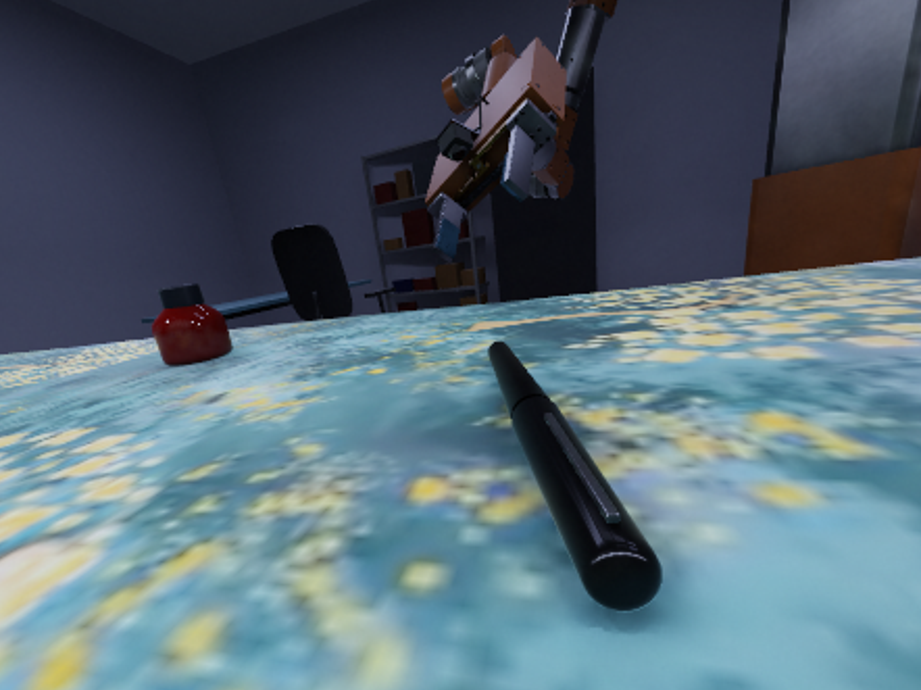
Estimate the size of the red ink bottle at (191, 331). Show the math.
Physical span ≈ 3.8 cm
Edges: (187, 306), (196, 362)
Span in pixels = √((196 − 187)² + (362 − 306)²) = 57 px
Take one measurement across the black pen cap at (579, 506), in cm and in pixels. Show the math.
Physical span ≈ 1.0 cm
Edges: (554, 523), (610, 486)
Span in pixels = √((610 − 554)² + (523 − 486)²) = 67 px
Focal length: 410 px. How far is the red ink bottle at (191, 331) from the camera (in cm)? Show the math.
Depth = focal length × physical span ÷ span in pixels = 410 × 3.8 ÷ 57 = 27.3 cm
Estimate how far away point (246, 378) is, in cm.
22.0
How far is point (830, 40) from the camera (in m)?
0.416
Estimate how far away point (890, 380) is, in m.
0.112
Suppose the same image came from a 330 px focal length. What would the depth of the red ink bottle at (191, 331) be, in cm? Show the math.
Depth = focal length × physical span ÷ span in pixels = 330 × 3.8 ÷ 57 = 22.0 cm
